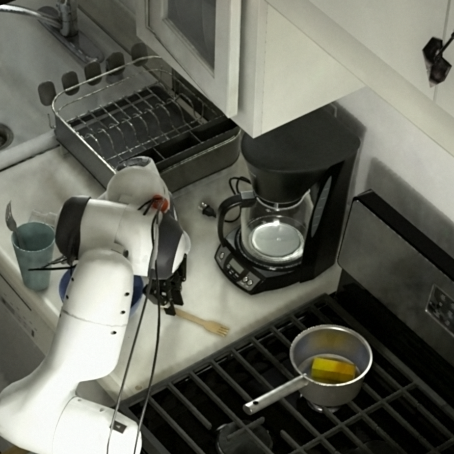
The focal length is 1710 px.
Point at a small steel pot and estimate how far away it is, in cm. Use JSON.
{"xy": [334, 339], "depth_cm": 331.6}
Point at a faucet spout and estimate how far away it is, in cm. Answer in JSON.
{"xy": [55, 22], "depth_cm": 403.7}
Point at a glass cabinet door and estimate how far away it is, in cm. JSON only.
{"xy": [193, 34], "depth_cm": 314.8}
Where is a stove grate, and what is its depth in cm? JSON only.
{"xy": [210, 360], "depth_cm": 334.2}
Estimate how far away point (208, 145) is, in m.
3.627
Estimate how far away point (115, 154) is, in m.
3.733
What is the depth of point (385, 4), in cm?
261.4
